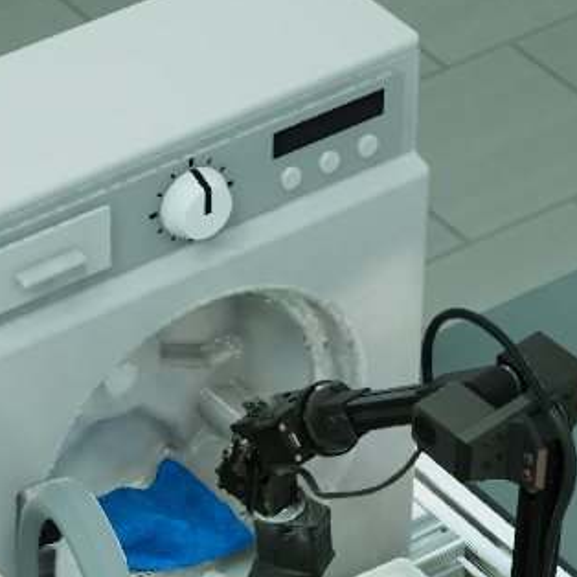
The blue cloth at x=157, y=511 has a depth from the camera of two hundred seventy-five centimetres.
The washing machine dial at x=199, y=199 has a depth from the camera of two hundred fifty-four centimetres.
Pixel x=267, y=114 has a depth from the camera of two hundred fifty-seven centimetres.
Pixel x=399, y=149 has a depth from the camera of two hundred sixty-six centimetres.
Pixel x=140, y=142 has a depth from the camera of two hundred fifty-two centimetres.
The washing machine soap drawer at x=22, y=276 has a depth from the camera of two hundred forty-nine centimetres.
